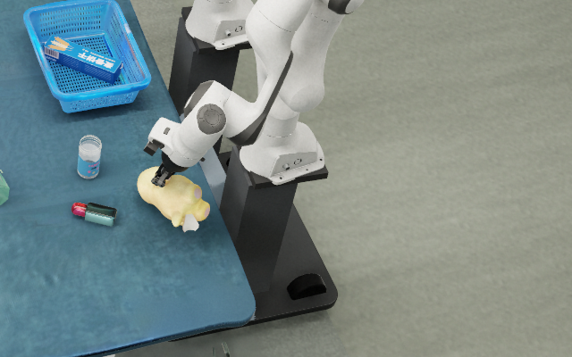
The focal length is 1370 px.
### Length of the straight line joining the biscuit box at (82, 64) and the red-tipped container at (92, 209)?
The vector from the biscuit box at (82, 64) to the red-tipped container at (92, 209) has a length of 0.50 meters.

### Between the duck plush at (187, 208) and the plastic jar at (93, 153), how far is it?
The real-world distance between the plastic jar at (93, 153) and the duck plush at (187, 208) is approximately 0.28 meters.

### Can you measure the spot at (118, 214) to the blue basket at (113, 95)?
distance from the spot at (118, 214) to the blue basket at (113, 95) is roughly 0.36 meters

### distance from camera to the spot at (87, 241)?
The camera is separated from the spot at (87, 241) by 3.33 meters.

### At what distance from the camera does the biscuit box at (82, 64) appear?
The z-distance from the camera to the biscuit box at (82, 64) is 3.66 meters.

